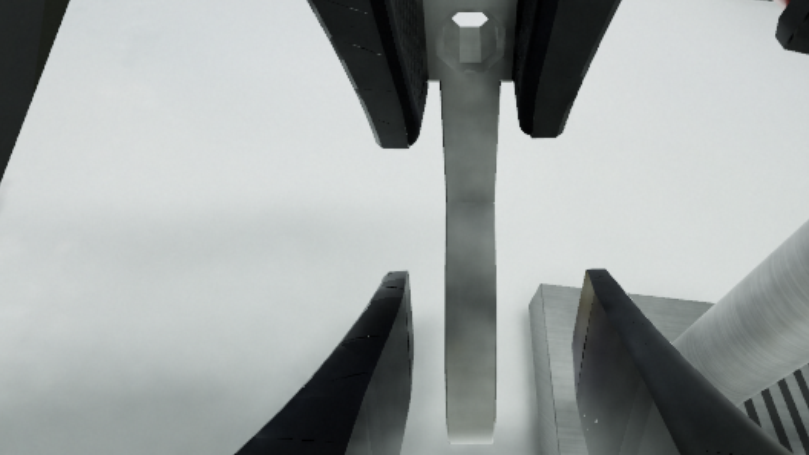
> How far must the fingertips go to be at point [68, 77]?
Close to 25.4cm.
> How much left-right adjustment before the fingers are lined up with point [28, 193]?
17.5cm to the left.
